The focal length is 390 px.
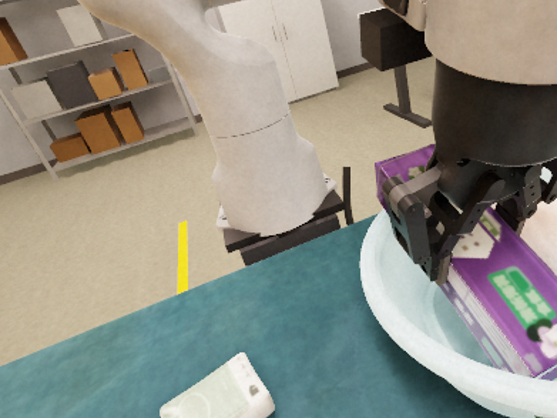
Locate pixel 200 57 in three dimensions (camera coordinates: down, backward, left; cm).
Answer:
(-16.5, -43.0, 8.2)

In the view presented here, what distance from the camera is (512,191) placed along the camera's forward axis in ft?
0.724

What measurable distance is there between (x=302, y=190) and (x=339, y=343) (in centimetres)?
22.7

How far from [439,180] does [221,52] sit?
0.315 metres

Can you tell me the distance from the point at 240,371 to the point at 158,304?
7.37 inches

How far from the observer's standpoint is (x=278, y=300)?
1.410 ft

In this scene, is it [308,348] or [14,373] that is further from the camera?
[14,373]

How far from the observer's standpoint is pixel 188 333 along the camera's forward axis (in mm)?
433

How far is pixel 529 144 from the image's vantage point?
6.24 inches

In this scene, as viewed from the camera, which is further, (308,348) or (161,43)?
(161,43)

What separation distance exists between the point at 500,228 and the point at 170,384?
0.318 m

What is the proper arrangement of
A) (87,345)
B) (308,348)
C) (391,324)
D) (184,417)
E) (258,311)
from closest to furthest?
(391,324)
(184,417)
(308,348)
(258,311)
(87,345)

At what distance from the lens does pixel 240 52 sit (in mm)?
438

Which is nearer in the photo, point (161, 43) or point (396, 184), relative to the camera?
point (396, 184)

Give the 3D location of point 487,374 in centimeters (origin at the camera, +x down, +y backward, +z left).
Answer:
(9.0, -20.0, -11.4)

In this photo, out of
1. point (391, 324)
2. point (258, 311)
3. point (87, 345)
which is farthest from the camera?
point (87, 345)

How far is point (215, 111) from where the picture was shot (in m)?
0.468

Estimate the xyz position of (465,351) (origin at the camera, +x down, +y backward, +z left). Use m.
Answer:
(0.116, -0.301, -0.152)

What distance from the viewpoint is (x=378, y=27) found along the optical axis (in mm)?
197

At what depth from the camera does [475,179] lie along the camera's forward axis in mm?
200

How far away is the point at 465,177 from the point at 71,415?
0.396 metres

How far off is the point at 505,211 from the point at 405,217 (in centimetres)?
11.2

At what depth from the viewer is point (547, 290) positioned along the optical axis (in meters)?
0.228
